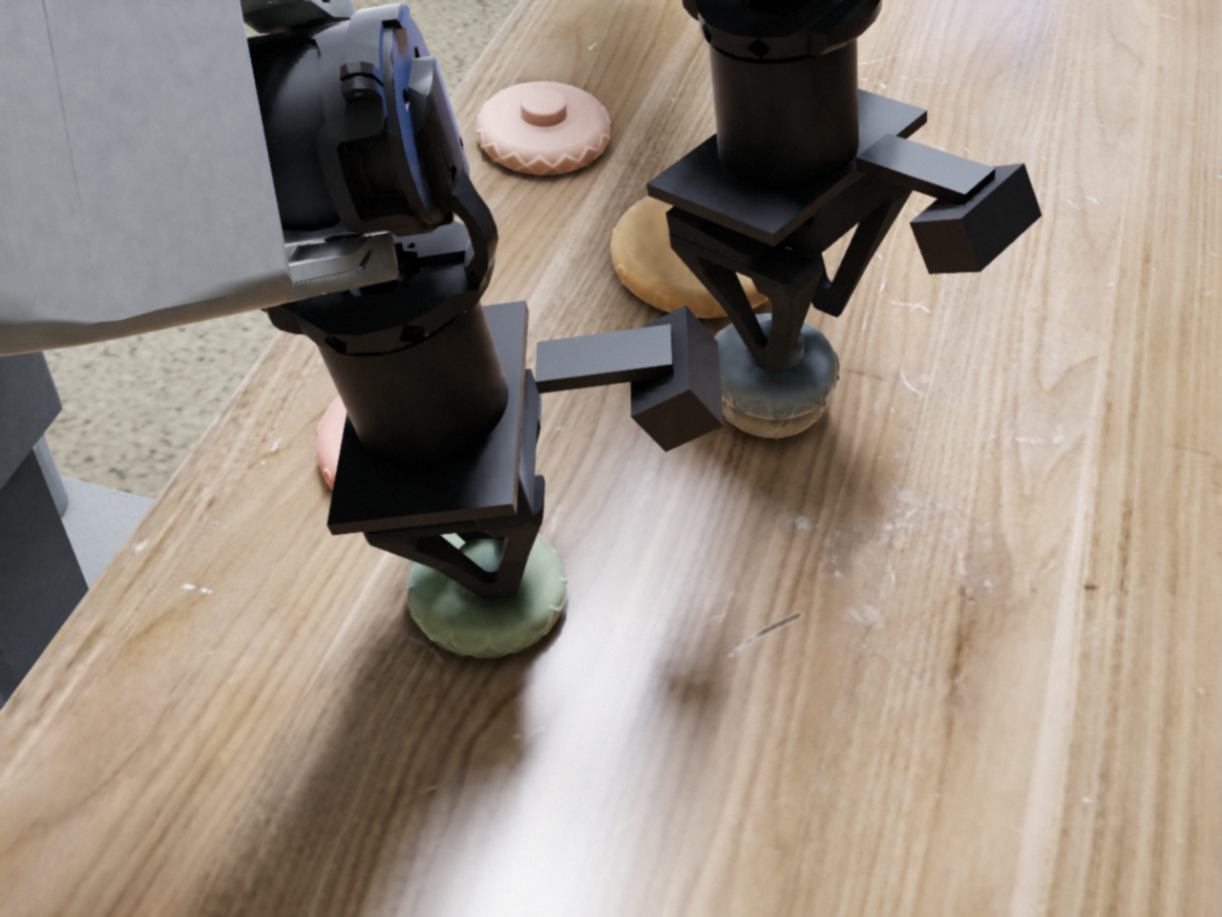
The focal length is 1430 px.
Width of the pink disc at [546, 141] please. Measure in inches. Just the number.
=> 3
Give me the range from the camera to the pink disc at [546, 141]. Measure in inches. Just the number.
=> 31
